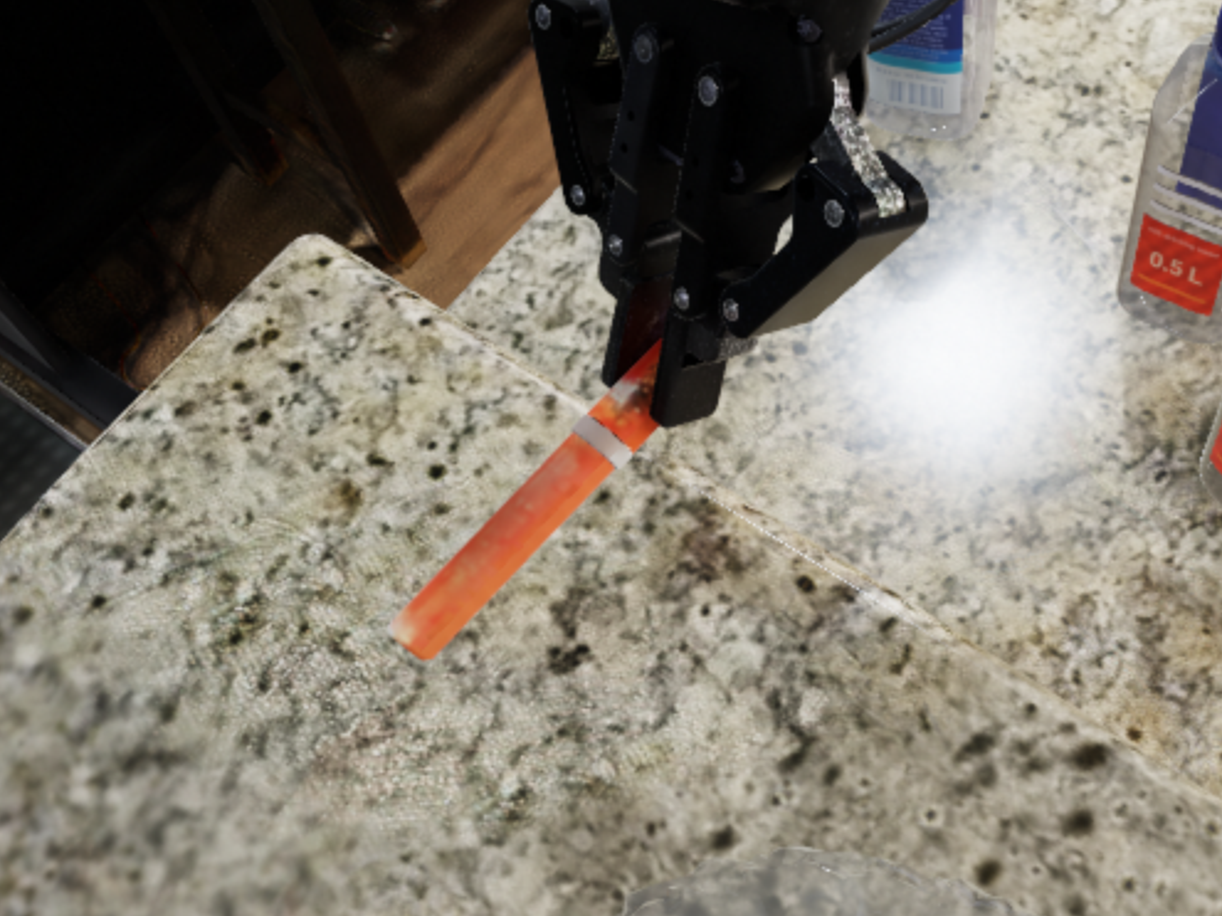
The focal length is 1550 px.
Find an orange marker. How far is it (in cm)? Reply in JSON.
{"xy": [455, 583], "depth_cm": 44.6}
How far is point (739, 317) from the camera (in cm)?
40.3
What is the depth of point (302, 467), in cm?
61.9
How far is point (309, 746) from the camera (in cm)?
57.1
